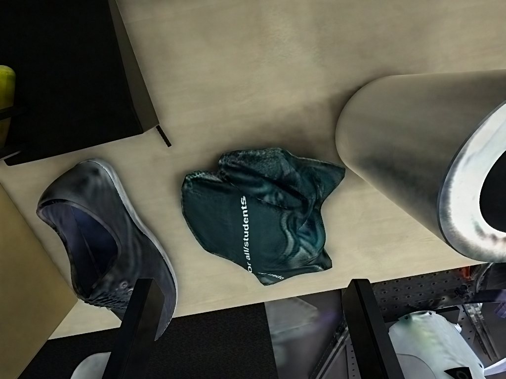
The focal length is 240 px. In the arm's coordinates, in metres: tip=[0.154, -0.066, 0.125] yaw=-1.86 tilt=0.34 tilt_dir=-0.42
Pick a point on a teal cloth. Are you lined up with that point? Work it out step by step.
Teal cloth: pixel (232, 206)
Where the gripper would land: (247, 176)
Error right in the picture ~ -0.014 m
Error up in the picture ~ -0.025 m
Picture right, in the arm's axes = (cos(yaw), sin(yaw)) = (cos(-1.86), sin(-1.86)) = (-0.285, -0.958)
Picture up, in the arm's axes = (-sin(yaw), cos(yaw)) = (0.958, -0.285)
Move = error right * picture right + error up * picture up = -0.014 * (-0.285, -0.958) + (-0.025) * (0.958, -0.285) = (-0.020, 0.021) m
Goal = tip + move = (0.154, -0.066) + (-0.020, 0.021) = (0.134, -0.045) m
Length of the move = sqrt((-0.020)**2 + 0.021**2) = 0.029 m
Lined up (within 0.02 m)? 0.029 >= 0.02, so no
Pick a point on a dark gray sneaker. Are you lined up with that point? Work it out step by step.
Dark gray sneaker: pixel (89, 210)
Where the gripper would land: (247, 176)
Error right in the picture ~ -0.137 m
Error up in the picture ~ -0.017 m
Picture right, in the arm's axes = (cos(yaw), sin(yaw)) = (cos(-1.86), sin(-1.86)) = (-0.285, -0.958)
Picture up, in the arm's axes = (-sin(yaw), cos(yaw)) = (0.958, -0.285)
Move = error right * picture right + error up * picture up = -0.137 * (-0.285, -0.958) + (-0.017) * (0.958, -0.285) = (0.023, 0.136) m
Goal = tip + move = (0.154, -0.066) + (0.023, 0.136) = (0.177, 0.070) m
Length of the move = sqrt(0.023**2 + 0.136**2) = 0.138 m
Lined up (within 0.02 m)? 0.138 >= 0.02, so no
